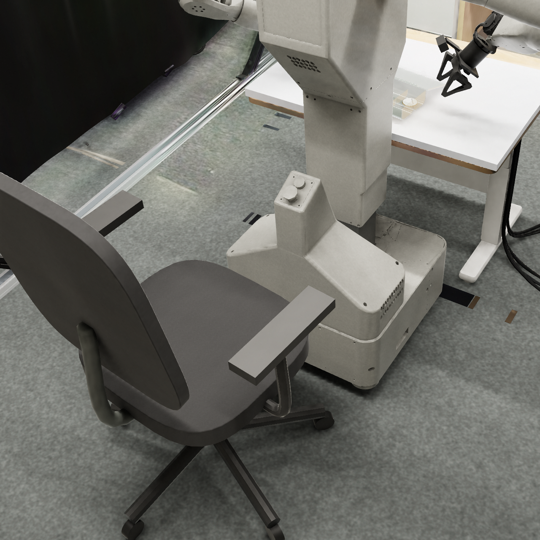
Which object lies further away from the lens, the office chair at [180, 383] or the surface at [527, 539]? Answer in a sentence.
The surface at [527, 539], it's more distant.
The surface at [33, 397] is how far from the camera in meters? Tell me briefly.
About 2.5 meters.
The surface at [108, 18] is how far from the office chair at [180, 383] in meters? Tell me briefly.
Roughly 2.2 meters.
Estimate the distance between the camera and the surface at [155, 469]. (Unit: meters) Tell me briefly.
Roughly 2.3 meters.
